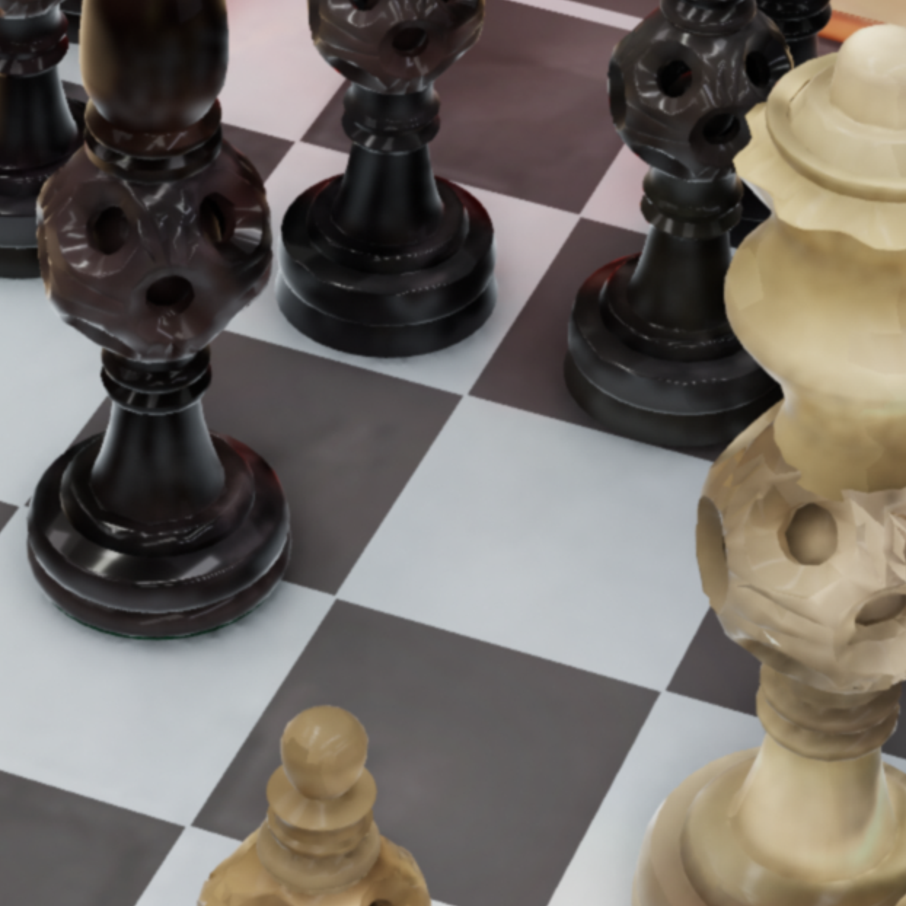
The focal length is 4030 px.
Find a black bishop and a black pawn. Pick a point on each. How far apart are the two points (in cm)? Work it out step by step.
Black bishop: pixel (137, 558), depth ≈ 44.9 cm
Black pawn: pixel (375, 229), depth ≈ 49.1 cm
Difference in the image plane ≈ 4.5 cm
Depth difference = 49.1 - 44.9 = 4.2 cm
Straight-line distance = sqrt(difference in the image plane^2 + depth difference^2) = sqrt(4.5^2 + 4.2^2) = 6.2 cm
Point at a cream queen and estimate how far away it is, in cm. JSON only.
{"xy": [842, 526], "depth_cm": 37.9}
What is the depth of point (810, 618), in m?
0.380
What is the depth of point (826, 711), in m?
0.398
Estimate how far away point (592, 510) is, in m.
0.474
